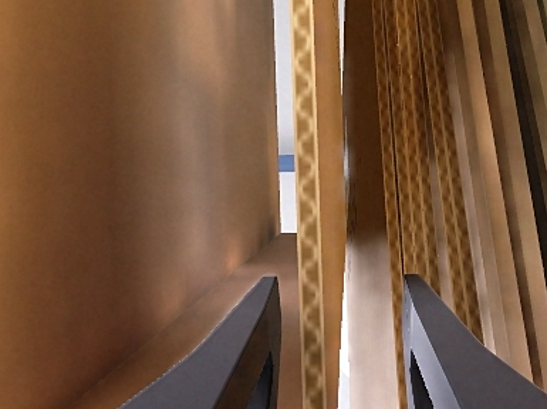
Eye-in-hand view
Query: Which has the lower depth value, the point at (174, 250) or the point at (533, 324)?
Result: The point at (533, 324), I think.
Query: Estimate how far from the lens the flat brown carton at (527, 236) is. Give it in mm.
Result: Somewhere near 164 mm.
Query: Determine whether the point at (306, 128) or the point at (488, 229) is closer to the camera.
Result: The point at (306, 128), by the look of it.
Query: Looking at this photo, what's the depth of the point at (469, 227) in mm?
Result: I'd estimate 179 mm.
